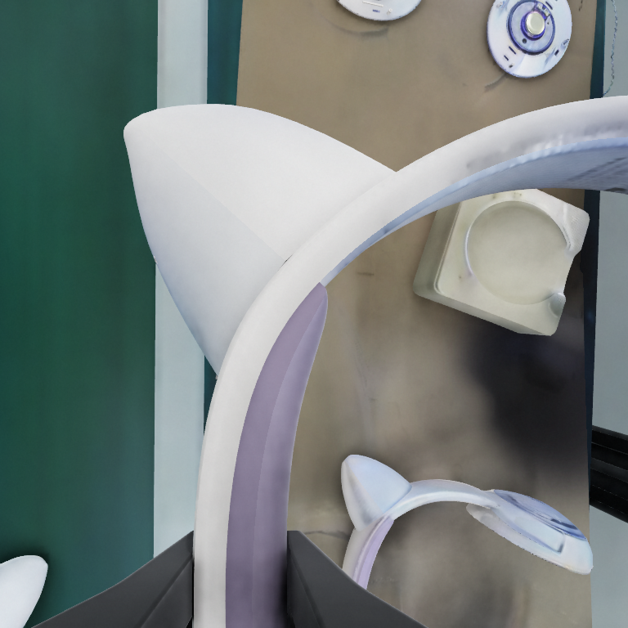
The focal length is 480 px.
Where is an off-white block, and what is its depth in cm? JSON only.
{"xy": [526, 264], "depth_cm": 39.5}
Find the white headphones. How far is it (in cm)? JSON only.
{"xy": [247, 197], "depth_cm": 8.0}
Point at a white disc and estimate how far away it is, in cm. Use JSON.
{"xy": [520, 48], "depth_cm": 40.1}
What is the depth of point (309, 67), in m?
0.371
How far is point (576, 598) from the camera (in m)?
0.430
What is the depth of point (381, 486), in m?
0.363
